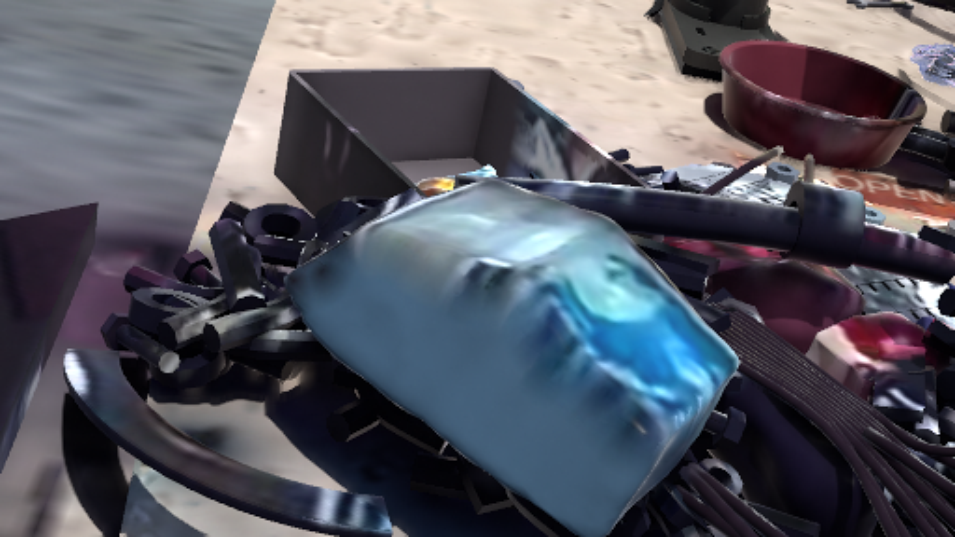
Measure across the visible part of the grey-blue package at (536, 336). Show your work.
Real span: about 12.7 cm
Edges: (378, 216), (686, 451)
Span in the image = sqrt((686 - 378)^2 + (451 - 216)^2) = 387 px
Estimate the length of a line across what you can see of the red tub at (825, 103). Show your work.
Real span: about 10.9 cm
Edges: (724, 82), (909, 129)
Span in the image = sqrt((909 - 724)^2 + (129 - 82)^2) = 191 px
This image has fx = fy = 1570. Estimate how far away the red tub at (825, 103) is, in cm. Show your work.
Depth = focal length * real span / span in the image = 1570 * 10.9 / 191 = 89.6 cm
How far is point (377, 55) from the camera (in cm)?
91.8
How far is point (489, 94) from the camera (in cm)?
77.9
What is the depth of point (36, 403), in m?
0.555
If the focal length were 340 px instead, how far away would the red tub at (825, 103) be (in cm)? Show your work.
Depth = focal length * real span / span in the image = 340 * 10.9 / 191 = 19.4 cm
